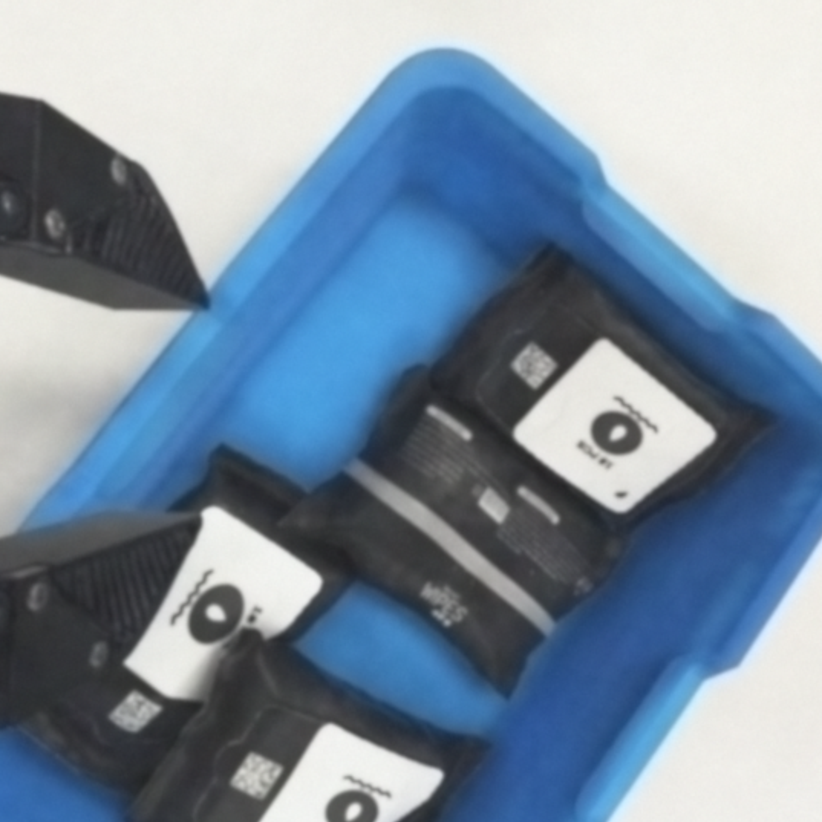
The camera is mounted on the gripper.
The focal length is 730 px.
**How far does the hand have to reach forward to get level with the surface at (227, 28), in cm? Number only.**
10.5

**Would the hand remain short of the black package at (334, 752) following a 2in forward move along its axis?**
yes

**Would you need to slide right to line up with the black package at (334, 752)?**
yes

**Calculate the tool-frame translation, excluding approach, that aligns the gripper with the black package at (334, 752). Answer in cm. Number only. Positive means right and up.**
[2.1, -13.0]

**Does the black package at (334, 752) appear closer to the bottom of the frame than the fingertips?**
yes

